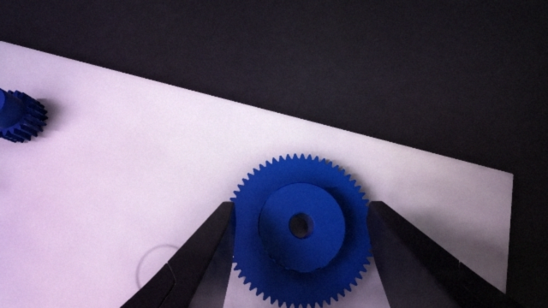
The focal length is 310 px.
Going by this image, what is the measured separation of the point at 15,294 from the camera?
4.99 inches

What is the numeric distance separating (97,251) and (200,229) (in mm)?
71

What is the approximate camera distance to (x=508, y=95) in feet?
0.524

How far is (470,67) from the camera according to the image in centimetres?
16.4

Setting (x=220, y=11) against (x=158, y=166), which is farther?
(x=220, y=11)

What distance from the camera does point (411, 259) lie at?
0.080 metres

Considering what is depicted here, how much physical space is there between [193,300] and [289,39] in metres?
0.141

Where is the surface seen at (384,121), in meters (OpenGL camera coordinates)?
(0.056, 0.017, -0.155)

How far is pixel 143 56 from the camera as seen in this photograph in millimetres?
165

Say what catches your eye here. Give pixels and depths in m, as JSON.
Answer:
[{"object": "large blue disc", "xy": [324, 277], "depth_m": 0.120}]

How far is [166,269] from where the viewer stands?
75mm

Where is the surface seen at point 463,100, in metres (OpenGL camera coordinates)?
(0.098, 0.028, -0.159)

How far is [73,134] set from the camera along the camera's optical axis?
0.146 meters

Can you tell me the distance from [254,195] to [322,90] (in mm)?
69

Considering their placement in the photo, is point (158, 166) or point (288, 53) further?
point (288, 53)

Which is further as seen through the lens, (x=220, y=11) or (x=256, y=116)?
(x=220, y=11)

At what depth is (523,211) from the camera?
14.3cm

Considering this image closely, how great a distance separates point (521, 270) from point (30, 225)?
0.715ft
